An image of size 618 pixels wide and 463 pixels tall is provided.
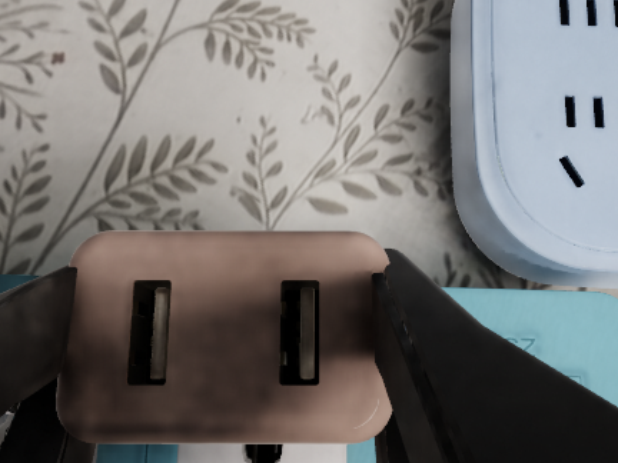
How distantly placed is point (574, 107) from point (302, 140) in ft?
0.228

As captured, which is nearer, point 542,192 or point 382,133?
point 542,192

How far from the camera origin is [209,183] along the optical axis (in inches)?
6.76

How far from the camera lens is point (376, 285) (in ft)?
0.236

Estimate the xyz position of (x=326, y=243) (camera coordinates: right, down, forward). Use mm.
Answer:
(2, 1, 78)

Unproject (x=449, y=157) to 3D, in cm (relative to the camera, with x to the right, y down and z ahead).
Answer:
(3.8, -2.0, 17.2)

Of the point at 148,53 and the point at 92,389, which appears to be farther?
the point at 148,53

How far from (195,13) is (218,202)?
56 mm

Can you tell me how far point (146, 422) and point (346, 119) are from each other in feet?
0.385

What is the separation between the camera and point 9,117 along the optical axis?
0.176 meters

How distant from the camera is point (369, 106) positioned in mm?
175

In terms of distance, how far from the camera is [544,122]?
140 mm

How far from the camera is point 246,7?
18.2 cm

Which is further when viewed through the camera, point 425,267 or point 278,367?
point 425,267

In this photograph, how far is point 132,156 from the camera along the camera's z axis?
0.569ft

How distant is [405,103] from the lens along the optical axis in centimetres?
17.5

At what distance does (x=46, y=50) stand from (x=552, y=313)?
0.150 metres
